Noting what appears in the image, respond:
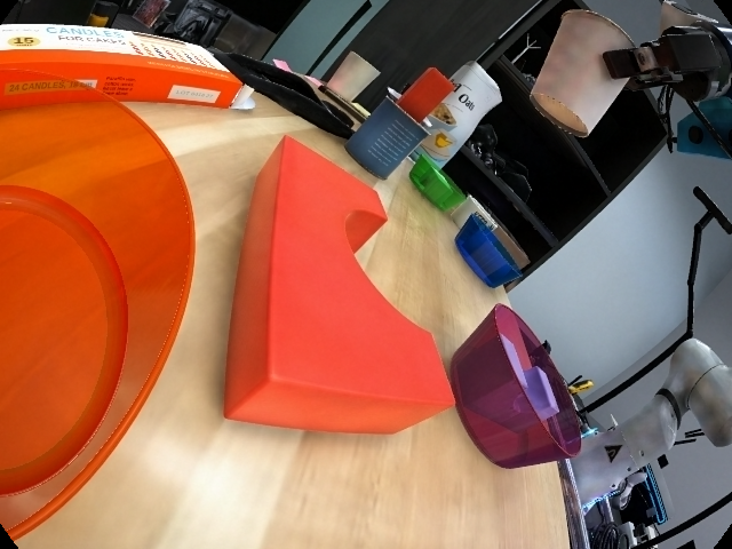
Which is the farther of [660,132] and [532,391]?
[660,132]

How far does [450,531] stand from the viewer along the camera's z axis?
0.10 meters

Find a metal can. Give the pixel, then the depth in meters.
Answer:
(396,141), 0.341 meters

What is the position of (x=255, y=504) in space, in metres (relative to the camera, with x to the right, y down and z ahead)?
(-0.032, 0.067, 0.067)

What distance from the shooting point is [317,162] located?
6.53 inches

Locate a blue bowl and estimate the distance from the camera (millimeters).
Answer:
(474, 232), 391 millimeters

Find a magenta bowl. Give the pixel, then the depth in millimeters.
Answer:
(485, 404), 145 millimeters

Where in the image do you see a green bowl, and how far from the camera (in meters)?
[423,176], 0.490 meters

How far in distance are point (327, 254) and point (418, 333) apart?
0.155 ft

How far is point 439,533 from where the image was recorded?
96 mm

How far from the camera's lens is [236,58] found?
0.29m

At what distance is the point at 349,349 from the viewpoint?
87mm

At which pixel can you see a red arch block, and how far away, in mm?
(341, 366), 80 mm

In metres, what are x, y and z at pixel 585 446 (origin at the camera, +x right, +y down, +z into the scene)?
(0.426, 0.335, 0.418)

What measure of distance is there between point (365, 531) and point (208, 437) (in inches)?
2.49

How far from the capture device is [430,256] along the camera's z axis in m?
0.31

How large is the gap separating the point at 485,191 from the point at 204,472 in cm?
166.6

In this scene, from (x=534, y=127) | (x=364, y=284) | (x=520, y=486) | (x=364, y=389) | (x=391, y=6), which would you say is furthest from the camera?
(x=534, y=127)

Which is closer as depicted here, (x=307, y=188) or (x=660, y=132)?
(x=307, y=188)

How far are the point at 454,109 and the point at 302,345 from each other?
2.254 feet

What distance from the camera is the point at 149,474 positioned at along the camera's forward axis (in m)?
0.05

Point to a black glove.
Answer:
(244, 70)

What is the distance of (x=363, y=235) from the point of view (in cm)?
18.8
